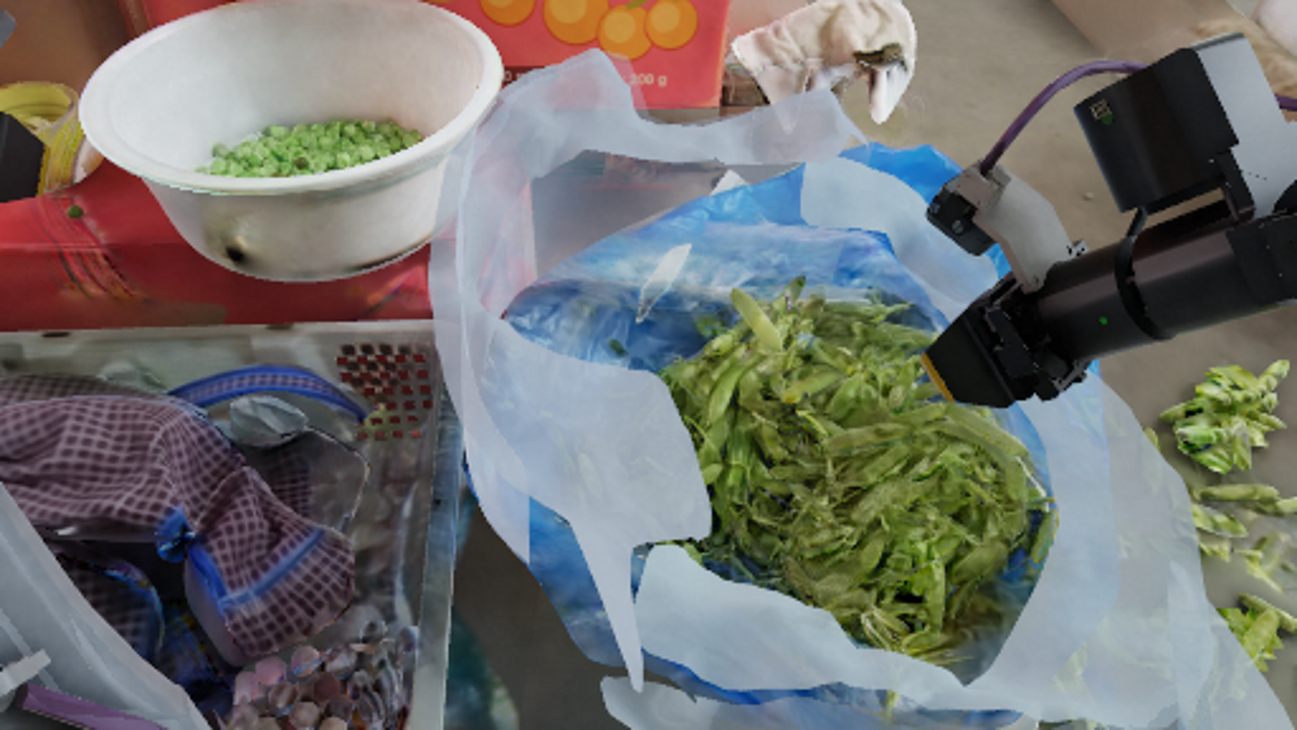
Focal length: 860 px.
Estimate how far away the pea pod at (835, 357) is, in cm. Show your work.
Actual span ≈ 6.5 cm
Edge pixels: (795, 335), (877, 380)
Span in pixels = √((877 - 795)² + (380 - 335)²) = 94 px
Distance from the camera = focal length · actual span / span in pixels = 860 · 6.5 / 94 = 59.5 cm
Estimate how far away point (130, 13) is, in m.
0.710
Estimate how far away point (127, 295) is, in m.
0.666
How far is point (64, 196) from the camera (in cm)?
66.2
